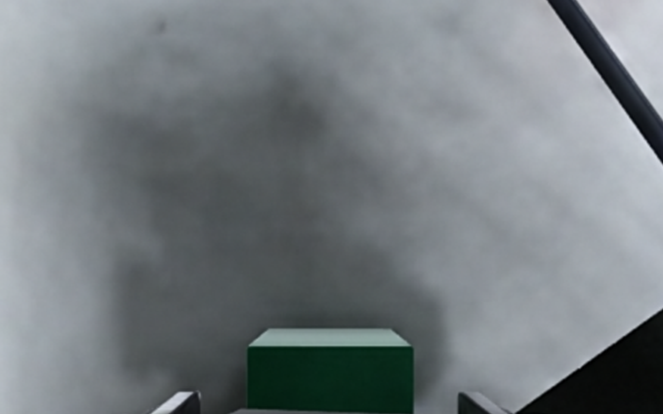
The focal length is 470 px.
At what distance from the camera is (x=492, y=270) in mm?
186

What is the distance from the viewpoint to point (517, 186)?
0.629 feet

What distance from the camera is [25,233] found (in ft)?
0.612

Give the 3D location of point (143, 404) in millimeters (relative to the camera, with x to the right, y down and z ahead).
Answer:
(-76, 82, 175)

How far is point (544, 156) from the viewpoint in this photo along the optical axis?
19.4 centimetres

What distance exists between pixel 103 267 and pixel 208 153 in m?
0.062

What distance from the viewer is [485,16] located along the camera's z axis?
0.203 meters

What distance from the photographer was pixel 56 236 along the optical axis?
186 millimetres

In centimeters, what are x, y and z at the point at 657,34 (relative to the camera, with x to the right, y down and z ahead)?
(12.8, -6.3, 20.3)

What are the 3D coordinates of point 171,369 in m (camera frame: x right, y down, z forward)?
(-0.065, 0.068, 0.178)

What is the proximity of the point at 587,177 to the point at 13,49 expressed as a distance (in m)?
0.234

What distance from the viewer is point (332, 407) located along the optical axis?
129 millimetres

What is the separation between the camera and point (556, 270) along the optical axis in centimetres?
18.6

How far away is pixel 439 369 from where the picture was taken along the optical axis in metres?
0.179

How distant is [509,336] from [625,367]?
908 millimetres
